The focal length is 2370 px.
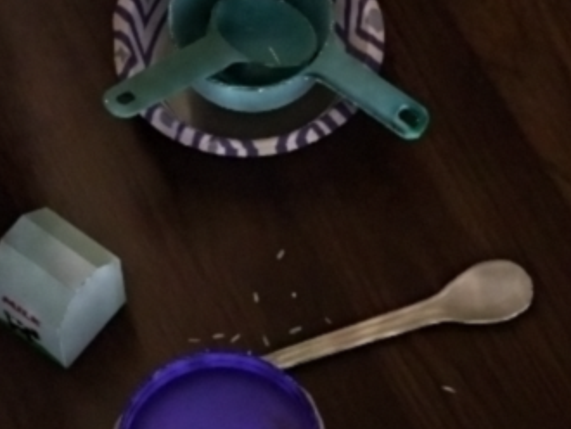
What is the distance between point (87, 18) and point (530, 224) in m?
0.281

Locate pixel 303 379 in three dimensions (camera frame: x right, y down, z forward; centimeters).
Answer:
(1.0, 8.8, 126.6)

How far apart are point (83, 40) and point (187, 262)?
15.2 cm

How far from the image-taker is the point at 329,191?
1.315 meters

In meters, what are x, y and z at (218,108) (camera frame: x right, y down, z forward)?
(-0.037, -0.060, 1.337)

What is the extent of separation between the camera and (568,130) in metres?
1.332

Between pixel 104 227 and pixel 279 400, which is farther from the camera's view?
pixel 104 227

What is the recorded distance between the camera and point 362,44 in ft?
4.329

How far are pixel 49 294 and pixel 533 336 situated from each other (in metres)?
0.263

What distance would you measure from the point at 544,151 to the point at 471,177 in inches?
1.75

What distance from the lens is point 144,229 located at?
1.305m

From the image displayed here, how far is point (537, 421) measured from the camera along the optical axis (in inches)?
49.44

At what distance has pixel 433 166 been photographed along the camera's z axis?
1.322m

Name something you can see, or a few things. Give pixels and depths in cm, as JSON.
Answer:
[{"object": "teal measuring cup", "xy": [270, 38], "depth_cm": 134.5}, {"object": "purple lid", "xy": [236, 416], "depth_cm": 109.2}, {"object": "wooden spoon", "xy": [454, 303], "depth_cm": 128.2}]

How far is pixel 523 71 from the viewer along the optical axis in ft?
4.425

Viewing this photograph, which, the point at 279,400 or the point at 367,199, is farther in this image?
the point at 367,199

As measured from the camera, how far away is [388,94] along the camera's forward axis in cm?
128.0
